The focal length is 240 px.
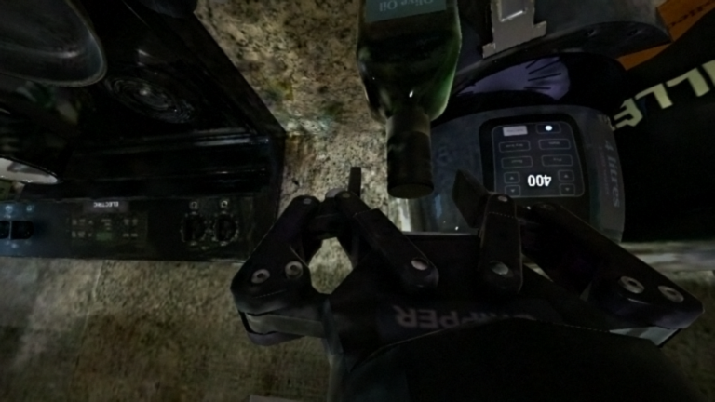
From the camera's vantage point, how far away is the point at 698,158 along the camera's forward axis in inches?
11.58

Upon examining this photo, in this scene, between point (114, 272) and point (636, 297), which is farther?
point (114, 272)

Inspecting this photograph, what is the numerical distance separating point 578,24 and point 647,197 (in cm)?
30.4

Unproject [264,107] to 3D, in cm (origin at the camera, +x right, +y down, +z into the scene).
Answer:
(-20.8, -21.0, 54.3)

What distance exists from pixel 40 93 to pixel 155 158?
20.0cm

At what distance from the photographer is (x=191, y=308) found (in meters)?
0.55

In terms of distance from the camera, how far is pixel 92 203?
0.57 m

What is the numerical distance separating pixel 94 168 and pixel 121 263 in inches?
10.23

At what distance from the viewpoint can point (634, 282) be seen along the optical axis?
7.4cm

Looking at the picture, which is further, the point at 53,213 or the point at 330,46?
the point at 53,213

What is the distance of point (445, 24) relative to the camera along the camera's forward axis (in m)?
0.15

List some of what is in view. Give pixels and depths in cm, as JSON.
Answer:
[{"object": "dark green oil bottle", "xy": [394, 89], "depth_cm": 16.5}]

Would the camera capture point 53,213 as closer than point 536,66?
No

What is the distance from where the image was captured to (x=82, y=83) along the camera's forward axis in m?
0.35

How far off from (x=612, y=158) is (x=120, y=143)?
37.16 inches

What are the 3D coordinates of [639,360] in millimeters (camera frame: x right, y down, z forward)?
(42, 24, 36)

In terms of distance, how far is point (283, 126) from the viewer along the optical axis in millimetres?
614

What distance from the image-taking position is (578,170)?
249mm
